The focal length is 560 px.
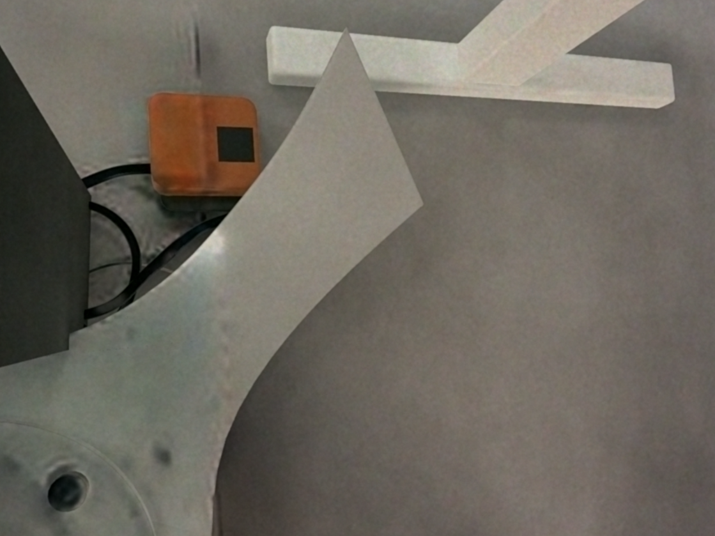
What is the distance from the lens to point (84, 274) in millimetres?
481

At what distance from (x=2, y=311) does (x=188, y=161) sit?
288mm

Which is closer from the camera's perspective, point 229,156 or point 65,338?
point 65,338

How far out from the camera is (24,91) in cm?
27.9

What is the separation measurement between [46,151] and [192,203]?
21.5cm

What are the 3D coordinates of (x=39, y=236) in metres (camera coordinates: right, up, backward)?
(-0.185, 0.018, -0.315)

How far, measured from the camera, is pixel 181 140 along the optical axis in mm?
510

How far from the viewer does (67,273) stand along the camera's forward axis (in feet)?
1.32

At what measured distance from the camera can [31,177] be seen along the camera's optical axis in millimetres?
296

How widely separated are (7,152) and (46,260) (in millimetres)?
100

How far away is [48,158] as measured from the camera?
33.5 cm

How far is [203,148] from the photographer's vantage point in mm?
516

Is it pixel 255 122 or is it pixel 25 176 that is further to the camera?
pixel 255 122

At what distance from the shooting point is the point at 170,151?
1.658ft

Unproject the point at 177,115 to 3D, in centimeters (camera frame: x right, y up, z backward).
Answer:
(-16.9, 14.1, -51.1)

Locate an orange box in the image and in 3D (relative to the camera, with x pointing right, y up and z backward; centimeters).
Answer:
[220, 170], at (-13.1, 9.2, -51.9)

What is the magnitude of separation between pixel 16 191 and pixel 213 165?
25.8cm

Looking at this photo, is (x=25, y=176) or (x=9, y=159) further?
(x=25, y=176)
